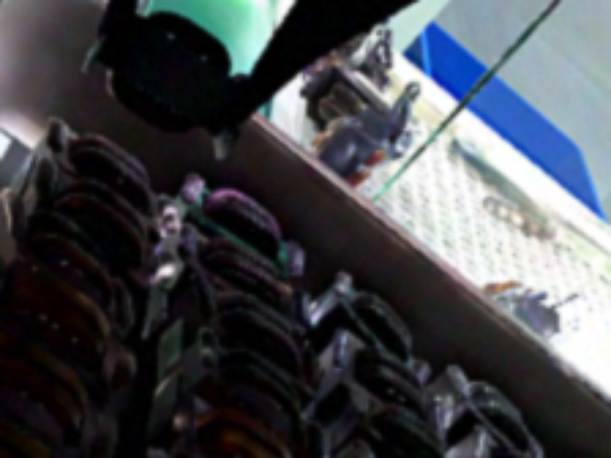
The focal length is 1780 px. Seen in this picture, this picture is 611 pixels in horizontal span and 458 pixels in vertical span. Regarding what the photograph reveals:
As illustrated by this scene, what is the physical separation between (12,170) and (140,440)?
0.428 ft

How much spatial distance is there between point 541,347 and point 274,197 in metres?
0.122

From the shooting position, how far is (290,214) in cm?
66.6

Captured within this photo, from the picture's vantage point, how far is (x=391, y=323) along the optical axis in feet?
2.137

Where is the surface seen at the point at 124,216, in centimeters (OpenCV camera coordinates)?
(-5.6, -0.4, 56.3)

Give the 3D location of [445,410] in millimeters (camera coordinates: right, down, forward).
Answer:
(52, 68, 662)

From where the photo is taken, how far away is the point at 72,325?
18.90 inches

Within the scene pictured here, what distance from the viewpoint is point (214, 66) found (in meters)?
0.561

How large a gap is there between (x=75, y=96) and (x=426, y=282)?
5.79 inches

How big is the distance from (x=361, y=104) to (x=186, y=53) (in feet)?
1.741

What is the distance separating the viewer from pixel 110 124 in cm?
65.2

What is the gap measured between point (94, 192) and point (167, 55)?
0.048 meters

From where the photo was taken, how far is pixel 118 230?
552 millimetres

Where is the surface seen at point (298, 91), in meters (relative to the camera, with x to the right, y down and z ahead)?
(-0.004, -0.086, 1.126)

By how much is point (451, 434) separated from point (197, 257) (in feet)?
0.397

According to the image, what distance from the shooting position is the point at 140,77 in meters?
0.558

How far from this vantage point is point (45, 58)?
64.2 cm

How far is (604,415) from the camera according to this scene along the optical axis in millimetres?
698
